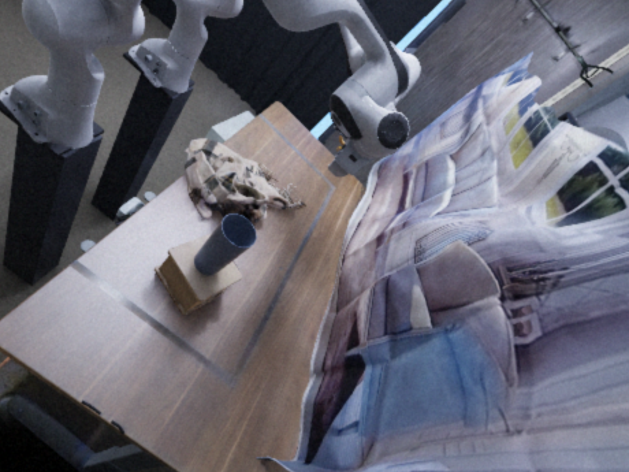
Input: distance the light wooden box at column 185, row 275 and the blue grey cup at column 242, row 236
[centimetres] Reply in plain English.
Output: I get 16.8 centimetres.
Input: distance the spot at column 521, row 257 and the spot at column 486, row 122
[centimetres] Reply in plain English.
Output: I get 87.8 centimetres.
Input: distance the spot at column 607, row 329 and the spot at column 360, row 37
[centimetres] Reply in plain English.
Output: I get 64.1 centimetres.
Input: distance the spot at column 579, row 259 and the spot at column 153, row 229
[centimetres] Reply in plain English.
Output: I get 95.1 centimetres.
